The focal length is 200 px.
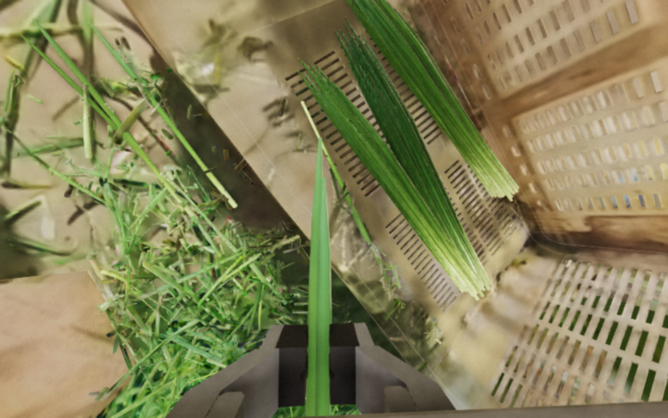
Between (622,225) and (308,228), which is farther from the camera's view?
(622,225)

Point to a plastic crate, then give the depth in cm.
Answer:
(597, 232), 32.0 cm

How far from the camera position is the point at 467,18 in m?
0.28

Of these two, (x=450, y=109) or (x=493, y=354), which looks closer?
(x=450, y=109)

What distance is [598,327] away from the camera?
0.37 metres

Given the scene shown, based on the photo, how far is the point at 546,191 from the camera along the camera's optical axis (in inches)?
13.28

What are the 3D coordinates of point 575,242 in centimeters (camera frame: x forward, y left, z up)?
(35.2, -43.2, -6.0)

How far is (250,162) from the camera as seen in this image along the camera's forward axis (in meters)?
0.24

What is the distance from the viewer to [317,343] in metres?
0.07

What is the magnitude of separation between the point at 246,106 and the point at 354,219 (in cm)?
19.5

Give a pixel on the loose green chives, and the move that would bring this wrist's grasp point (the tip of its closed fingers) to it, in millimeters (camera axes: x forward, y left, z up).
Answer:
(195,360), offset (179, 178, -146)

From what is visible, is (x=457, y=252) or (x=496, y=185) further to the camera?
(x=496, y=185)

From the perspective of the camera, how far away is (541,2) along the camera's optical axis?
0.23m

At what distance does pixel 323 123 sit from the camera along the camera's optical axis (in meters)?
0.26

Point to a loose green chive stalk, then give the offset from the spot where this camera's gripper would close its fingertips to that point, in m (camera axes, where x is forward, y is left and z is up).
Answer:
(102, 102), offset (0.145, 0.261, 0.177)

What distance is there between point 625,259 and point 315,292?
20.54 inches

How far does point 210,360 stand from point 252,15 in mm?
423

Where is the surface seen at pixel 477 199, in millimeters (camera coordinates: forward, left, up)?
(355, -260, 16)

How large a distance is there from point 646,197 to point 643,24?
20.7 cm

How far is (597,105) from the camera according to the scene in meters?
0.24
